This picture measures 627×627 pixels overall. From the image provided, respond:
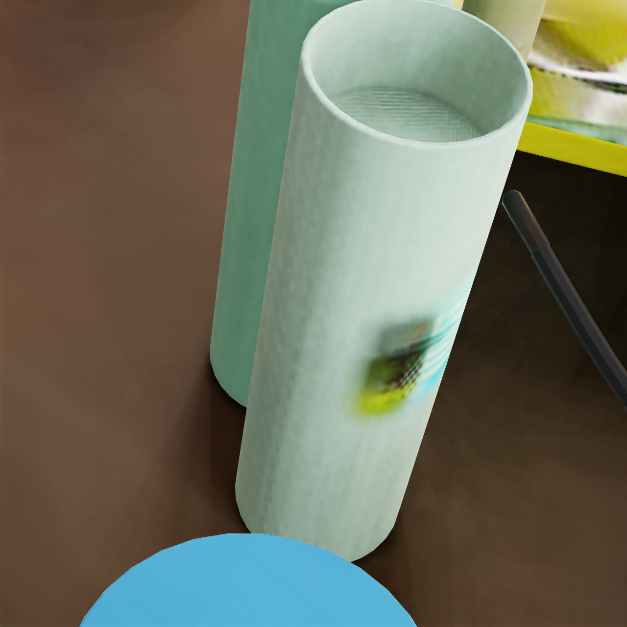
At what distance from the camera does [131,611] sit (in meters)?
0.461

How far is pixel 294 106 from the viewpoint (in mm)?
531

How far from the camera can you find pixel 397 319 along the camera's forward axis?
1.841ft

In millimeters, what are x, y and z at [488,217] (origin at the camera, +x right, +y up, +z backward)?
(63, 35, -544)

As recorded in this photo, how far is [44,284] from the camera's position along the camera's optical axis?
784 mm

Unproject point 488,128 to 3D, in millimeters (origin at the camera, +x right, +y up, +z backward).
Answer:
(65, 69, -561)

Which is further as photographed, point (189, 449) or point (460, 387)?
point (460, 387)

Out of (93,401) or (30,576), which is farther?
(93,401)

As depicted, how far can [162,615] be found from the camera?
0.461 meters

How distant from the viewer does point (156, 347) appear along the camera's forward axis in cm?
76.6

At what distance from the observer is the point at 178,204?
83.6 cm

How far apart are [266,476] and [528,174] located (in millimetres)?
315

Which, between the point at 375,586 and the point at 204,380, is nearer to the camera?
the point at 375,586

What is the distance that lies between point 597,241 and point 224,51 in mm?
258

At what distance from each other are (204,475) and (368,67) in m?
0.239

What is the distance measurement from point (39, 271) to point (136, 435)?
11.7cm

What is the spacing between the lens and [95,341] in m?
0.763
